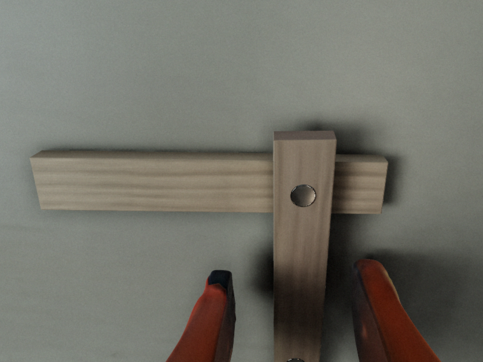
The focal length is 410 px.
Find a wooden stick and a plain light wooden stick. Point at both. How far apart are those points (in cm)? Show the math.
Wooden stick: at (308, 181), depth ≈ 11.8 cm
Plain light wooden stick: at (249, 183), depth ≈ 12.7 cm
Gap across the image ≈ 1.7 cm
Depth gap = 12.7 - 11.8 = 0.9 cm
Total distance = √(gap across the image² + depth gap²) = √(1.7² + 0.9²) = 1.9 cm
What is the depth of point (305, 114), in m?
0.126
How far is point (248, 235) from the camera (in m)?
0.143
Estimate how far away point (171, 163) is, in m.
0.124
